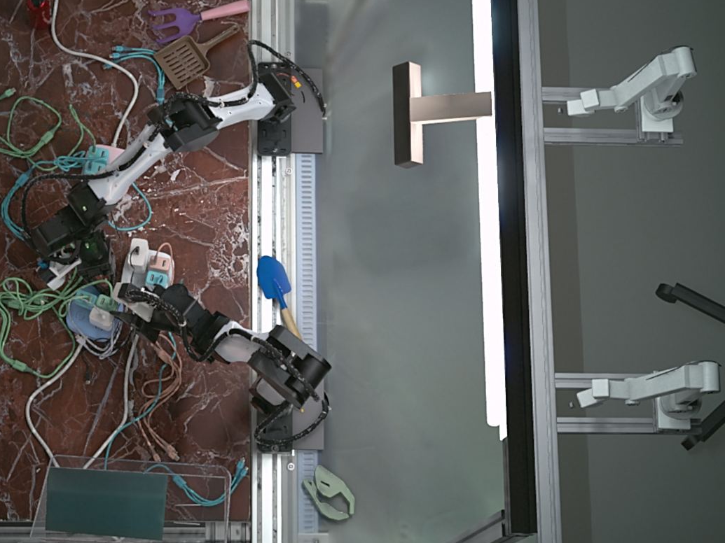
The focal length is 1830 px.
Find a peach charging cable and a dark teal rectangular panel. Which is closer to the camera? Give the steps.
Peach charging cable: at (173, 455), depth ≈ 358.2 cm
Dark teal rectangular panel: at (71, 495), depth ≈ 320.8 cm
Comparison: 320.8 < 358.2
Closer to the camera: dark teal rectangular panel
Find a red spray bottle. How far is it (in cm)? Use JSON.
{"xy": [38, 15], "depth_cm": 370.3}
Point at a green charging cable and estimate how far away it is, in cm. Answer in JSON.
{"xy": [23, 367], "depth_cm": 360.0}
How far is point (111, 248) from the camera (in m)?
3.685
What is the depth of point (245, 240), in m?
3.710
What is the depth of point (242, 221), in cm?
372.0
